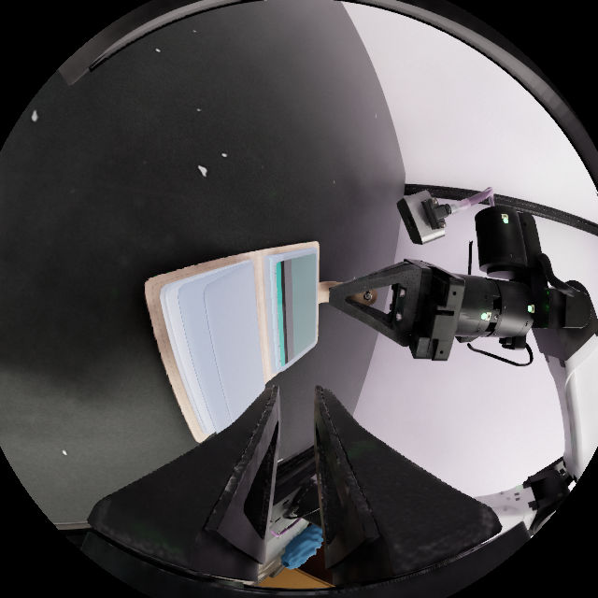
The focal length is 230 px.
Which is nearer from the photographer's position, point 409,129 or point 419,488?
point 419,488

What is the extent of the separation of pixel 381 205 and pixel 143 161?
15.48 inches

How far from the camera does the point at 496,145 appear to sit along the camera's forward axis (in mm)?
322

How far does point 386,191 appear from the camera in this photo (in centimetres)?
39.8

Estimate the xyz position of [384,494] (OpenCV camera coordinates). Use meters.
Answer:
(0.015, 0.034, 0.028)

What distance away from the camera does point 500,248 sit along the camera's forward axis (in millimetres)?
151

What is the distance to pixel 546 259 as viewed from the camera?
11.7 centimetres

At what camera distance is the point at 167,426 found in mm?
105

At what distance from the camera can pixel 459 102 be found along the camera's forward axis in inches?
10.95

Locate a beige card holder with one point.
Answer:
[216,299]

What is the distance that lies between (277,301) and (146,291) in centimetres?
9.5

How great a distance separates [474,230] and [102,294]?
2.502 feet

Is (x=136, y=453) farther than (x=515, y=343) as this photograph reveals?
No

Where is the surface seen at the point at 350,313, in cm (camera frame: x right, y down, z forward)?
(4.5, 1.3, 19.7)

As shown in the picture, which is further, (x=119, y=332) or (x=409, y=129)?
(x=409, y=129)

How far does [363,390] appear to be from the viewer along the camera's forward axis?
0.566 meters

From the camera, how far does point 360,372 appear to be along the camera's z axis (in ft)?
1.463

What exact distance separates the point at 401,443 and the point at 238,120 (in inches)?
26.59

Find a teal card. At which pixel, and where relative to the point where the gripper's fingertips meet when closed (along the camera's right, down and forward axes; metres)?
[281,278], offset (-0.011, -0.057, 0.072)
